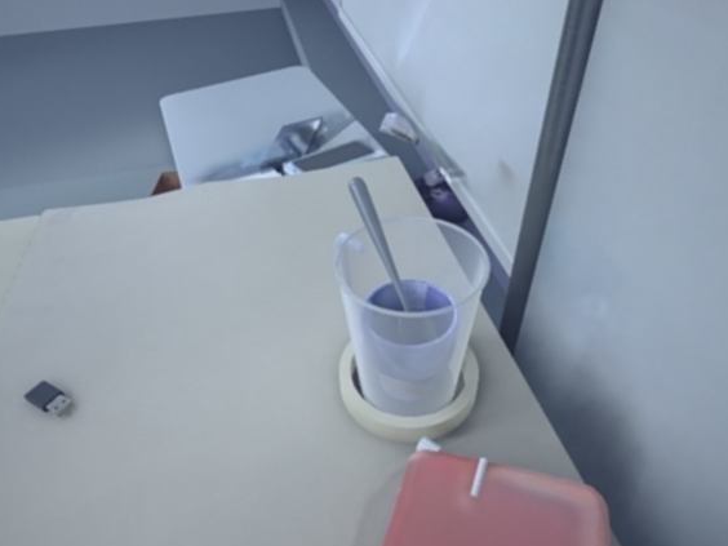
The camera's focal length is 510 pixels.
In terms of distance to the camera, between the grey spoon at (x=363, y=198) and the small black usb stick at (x=48, y=393) the larger belongs to the small black usb stick.
In terms of distance to the camera, between the point at (x=723, y=516) and the point at (x=230, y=172) the larger belongs to the point at (x=230, y=172).
In terms of distance to the camera, between the point at (x=493, y=452) and the point at (x=320, y=263) the larger belongs to the point at (x=320, y=263).
With the point at (x=349, y=523) set to zero depth, the point at (x=581, y=70) sits at 56 mm.
